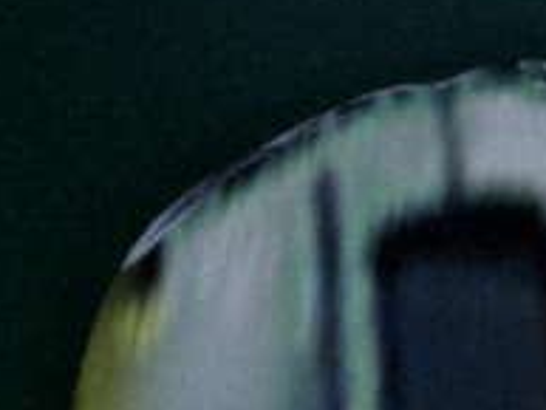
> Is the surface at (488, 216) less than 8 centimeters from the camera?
no
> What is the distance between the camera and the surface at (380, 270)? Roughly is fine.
It's 12 centimeters away.
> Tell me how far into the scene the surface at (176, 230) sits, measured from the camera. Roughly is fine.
It's 13 centimeters away.
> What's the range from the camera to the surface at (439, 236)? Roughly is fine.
Roughly 12 centimeters.
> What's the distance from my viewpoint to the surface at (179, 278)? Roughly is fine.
Depth: 13 centimeters.
